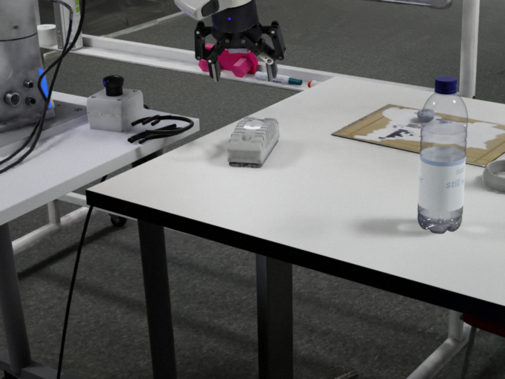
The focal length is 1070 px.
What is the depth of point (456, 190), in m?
1.448
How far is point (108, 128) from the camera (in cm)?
186.2
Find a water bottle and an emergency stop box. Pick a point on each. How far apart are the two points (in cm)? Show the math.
Water bottle: pixel (453, 121), depth ≈ 140.8 cm
Emergency stop box: pixel (119, 112), depth ≈ 184.0 cm
Gap in the image plane ≈ 49.7 cm
Depth gap = 184.0 − 140.8 = 43.2 cm
Straight-line distance = √(gap in the image plane² + depth gap²) = √(49.7² + 43.2²) = 65.9 cm
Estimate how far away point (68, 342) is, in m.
2.681
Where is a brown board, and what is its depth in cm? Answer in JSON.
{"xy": [385, 122], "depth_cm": 192.4}
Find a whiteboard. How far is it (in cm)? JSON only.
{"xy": [185, 60], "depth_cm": 262.0}
